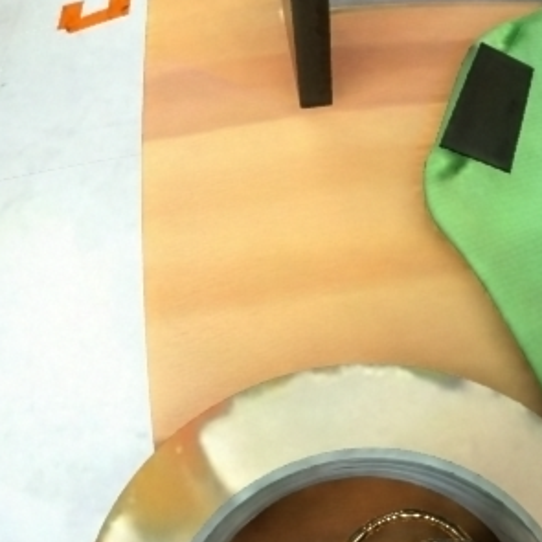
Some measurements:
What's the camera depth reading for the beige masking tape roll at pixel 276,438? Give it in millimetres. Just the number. 110
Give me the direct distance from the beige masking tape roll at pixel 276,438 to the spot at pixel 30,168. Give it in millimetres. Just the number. 956
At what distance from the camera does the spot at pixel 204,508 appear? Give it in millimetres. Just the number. 105
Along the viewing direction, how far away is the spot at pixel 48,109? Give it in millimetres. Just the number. 1012
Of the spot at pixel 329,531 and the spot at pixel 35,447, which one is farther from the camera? spot at pixel 35,447
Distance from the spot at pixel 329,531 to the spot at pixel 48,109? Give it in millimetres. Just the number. 1042
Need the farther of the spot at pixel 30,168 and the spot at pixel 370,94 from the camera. spot at pixel 30,168
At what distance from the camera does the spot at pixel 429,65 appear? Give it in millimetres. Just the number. 186
